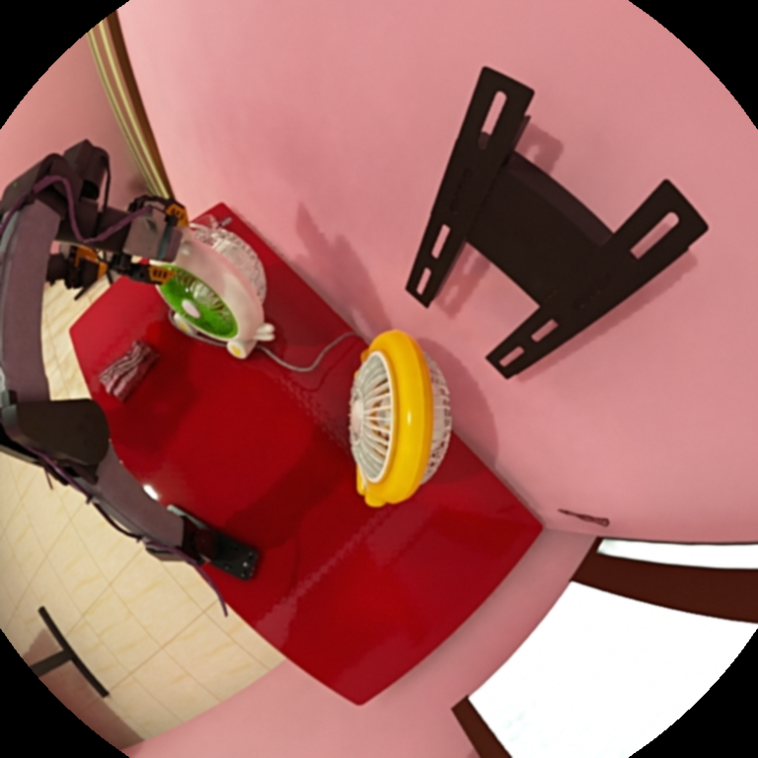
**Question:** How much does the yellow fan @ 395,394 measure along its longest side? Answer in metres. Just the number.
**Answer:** 0.209

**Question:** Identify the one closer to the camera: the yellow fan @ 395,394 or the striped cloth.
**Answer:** yellow fan

